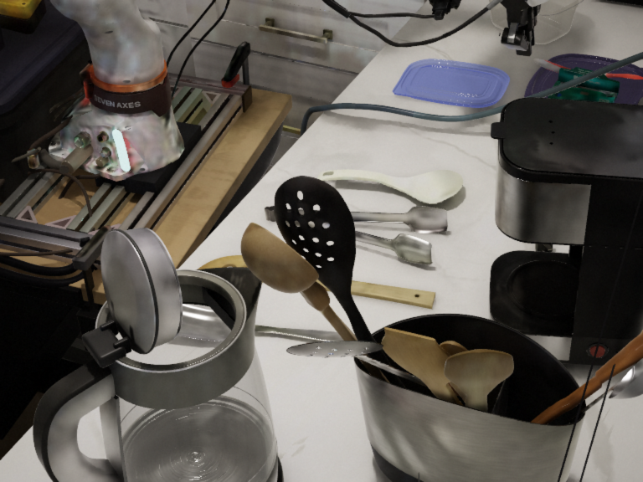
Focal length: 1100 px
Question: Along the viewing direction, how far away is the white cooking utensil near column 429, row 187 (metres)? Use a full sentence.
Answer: In camera coordinates, the white cooking utensil near column 429, row 187 has a depth of 1.47 meters.

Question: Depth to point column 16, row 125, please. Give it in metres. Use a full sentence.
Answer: The estimated depth of point column 16, row 125 from the camera is 1.72 meters.

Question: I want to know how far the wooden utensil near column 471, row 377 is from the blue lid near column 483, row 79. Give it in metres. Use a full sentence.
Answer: A straight line from the wooden utensil near column 471, row 377 to the blue lid near column 483, row 79 would be 0.88 meters long.

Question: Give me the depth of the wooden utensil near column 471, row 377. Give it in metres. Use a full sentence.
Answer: The estimated depth of the wooden utensil near column 471, row 377 from the camera is 0.88 meters.

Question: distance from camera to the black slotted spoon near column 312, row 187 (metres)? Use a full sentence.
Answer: The black slotted spoon near column 312, row 187 appears at a camera distance of 0.90 meters.

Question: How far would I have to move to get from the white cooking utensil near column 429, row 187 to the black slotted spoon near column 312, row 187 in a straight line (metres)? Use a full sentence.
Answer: Measured in 3D, the distance from the white cooking utensil near column 429, row 187 to the black slotted spoon near column 312, row 187 is 0.59 meters.

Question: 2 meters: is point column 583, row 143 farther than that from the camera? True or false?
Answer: false

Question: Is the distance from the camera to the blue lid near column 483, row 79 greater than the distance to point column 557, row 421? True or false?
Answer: true

